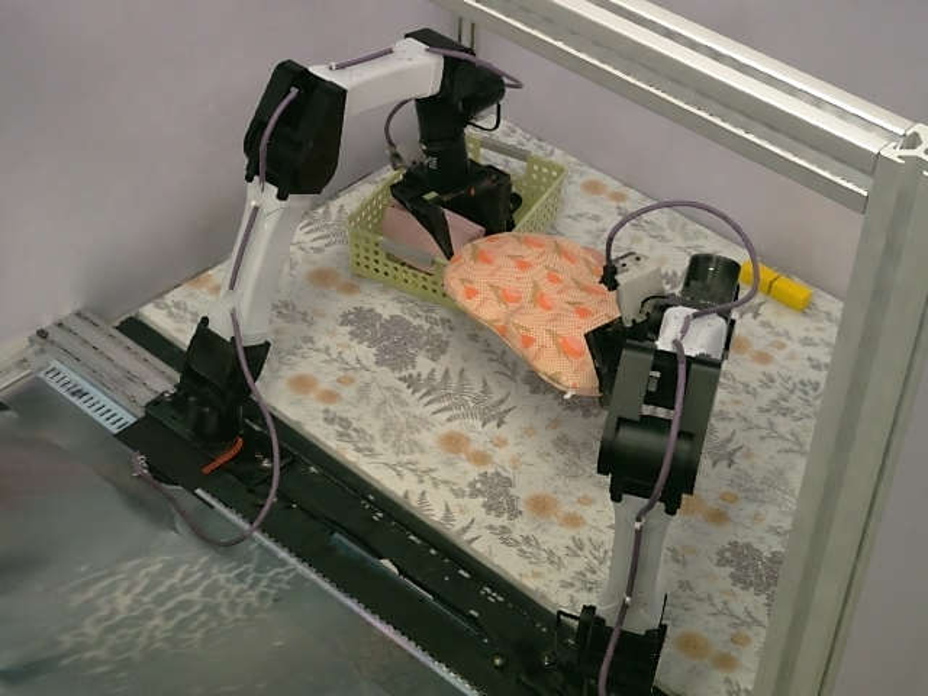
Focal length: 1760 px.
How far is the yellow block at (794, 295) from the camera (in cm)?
237.4
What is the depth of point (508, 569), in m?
2.003
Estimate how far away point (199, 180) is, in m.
2.385
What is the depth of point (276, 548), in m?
2.005
